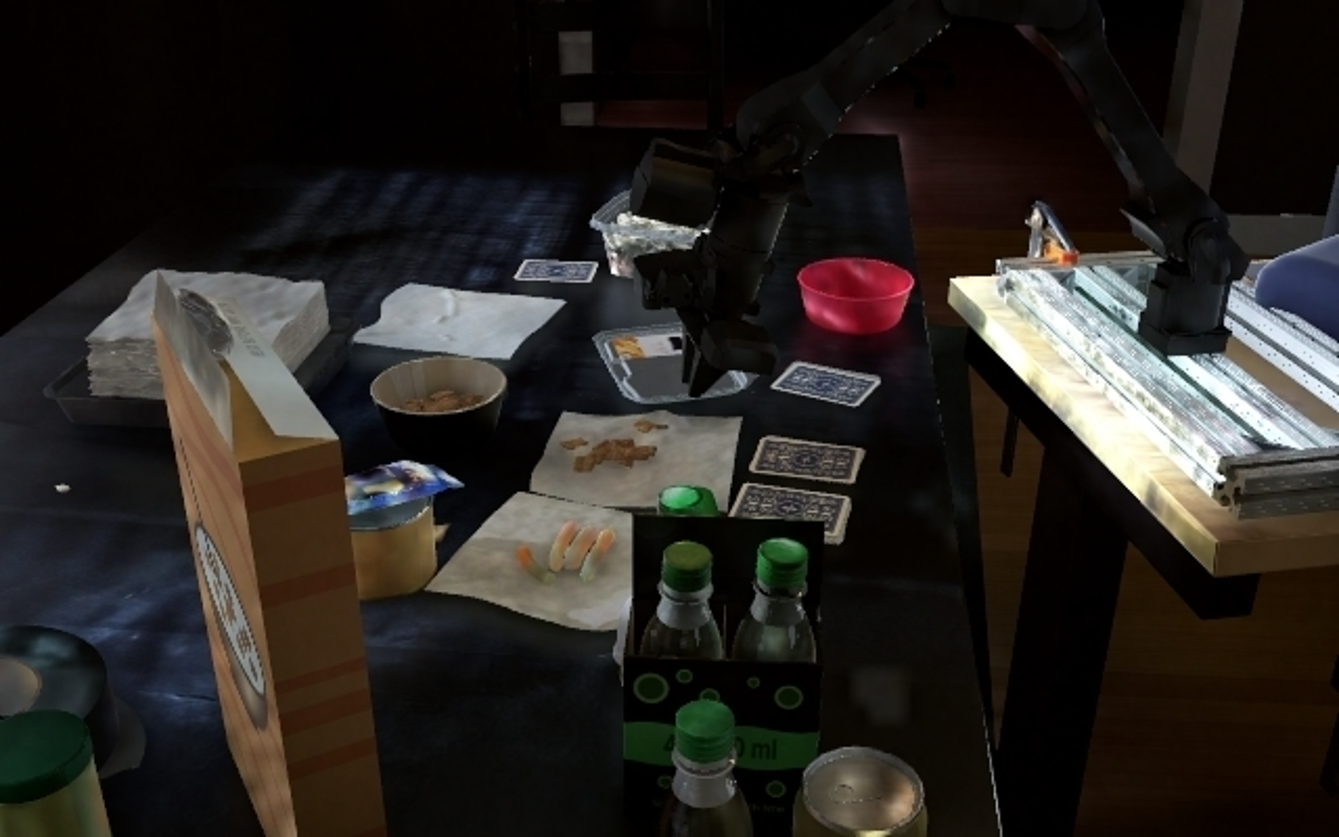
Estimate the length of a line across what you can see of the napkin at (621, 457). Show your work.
Actual size ~ 16.3 cm
Opposite edges: (544, 455), (733, 461)
Apparent size = sqrt((733 - 544)**2 + (461 - 455)**2) = 189 px
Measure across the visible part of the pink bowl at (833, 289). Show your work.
Actual size ~ 10.6 cm
Opposite edges: (803, 296), (907, 296)
Apparent size = 907 - 803 = 104 px
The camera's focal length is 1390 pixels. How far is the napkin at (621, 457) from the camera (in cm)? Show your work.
Depth = focal length * actual size / apparent size = 1390 * 16.3 / 189 = 119.9 cm
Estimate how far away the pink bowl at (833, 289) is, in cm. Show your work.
Depth = focal length * actual size / apparent size = 1390 * 10.6 / 104 = 141.7 cm
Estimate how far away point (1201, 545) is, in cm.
112.1
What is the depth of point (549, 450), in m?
1.20
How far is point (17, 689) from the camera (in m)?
0.87
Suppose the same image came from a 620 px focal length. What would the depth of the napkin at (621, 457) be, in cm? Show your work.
Depth = focal length * actual size / apparent size = 620 * 16.3 / 189 = 53.5 cm
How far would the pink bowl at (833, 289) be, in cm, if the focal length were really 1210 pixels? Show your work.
Depth = focal length * actual size / apparent size = 1210 * 10.6 / 104 = 123.3 cm
